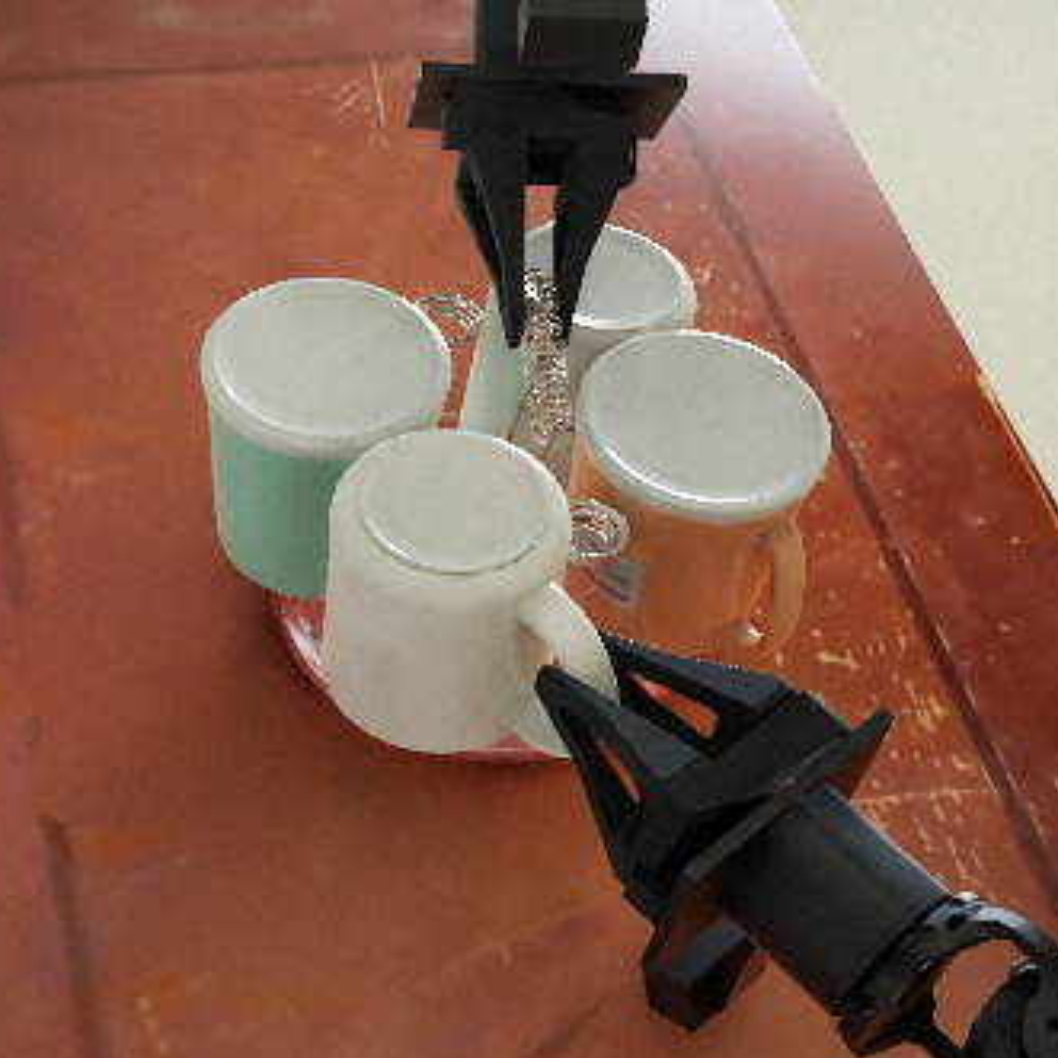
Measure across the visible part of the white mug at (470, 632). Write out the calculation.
Actual size ≈ 12.0 cm
Endpoints: (467, 751), (476, 431)
Apparent size = √((476 - 467)² + (751 - 431)²) = 320 px
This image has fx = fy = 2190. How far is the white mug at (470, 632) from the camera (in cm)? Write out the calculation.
Depth = focal length · actual size / apparent size = 2190 · 12.0 / 320 = 82.1 cm
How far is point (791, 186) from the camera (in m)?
1.16
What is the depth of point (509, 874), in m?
0.87
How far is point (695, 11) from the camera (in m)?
1.25
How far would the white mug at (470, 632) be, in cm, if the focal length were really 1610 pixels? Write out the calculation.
Depth = focal length · actual size / apparent size = 1610 · 12.0 / 320 = 60.4 cm
